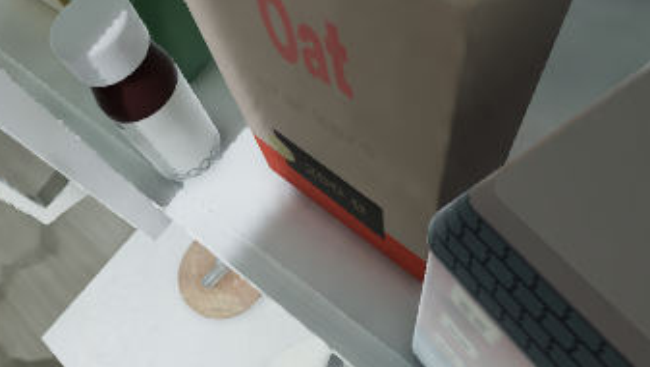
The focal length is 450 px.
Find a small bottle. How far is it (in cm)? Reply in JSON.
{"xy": [182, 122], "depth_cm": 25.7}
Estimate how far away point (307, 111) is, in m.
0.168
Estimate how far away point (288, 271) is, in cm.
25.9
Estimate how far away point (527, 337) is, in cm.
7.6
